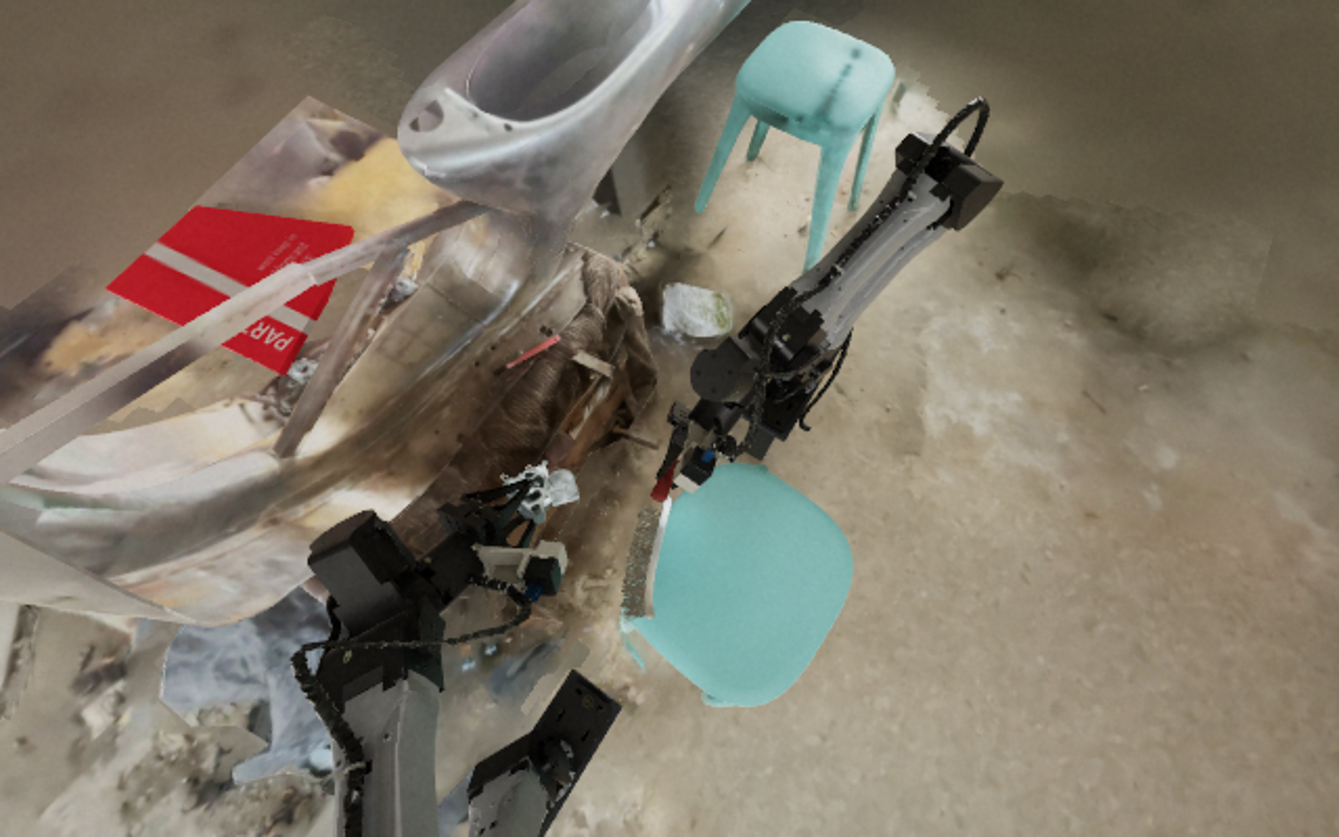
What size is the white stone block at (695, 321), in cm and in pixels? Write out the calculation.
True span ≈ 14.6 cm
Edges: (695, 287), (695, 342)
Span in pixels = 342 - 287 = 55 px
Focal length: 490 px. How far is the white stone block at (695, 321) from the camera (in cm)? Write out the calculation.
Depth = focal length * true span / span in pixels = 490 * 14.6 / 55 = 130.1 cm
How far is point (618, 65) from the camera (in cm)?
56.5
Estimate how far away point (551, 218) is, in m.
0.684
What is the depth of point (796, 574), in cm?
72.4
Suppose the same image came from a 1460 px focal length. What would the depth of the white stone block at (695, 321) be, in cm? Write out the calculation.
Depth = focal length * true span / span in pixels = 1460 * 14.6 / 55 = 387.6 cm
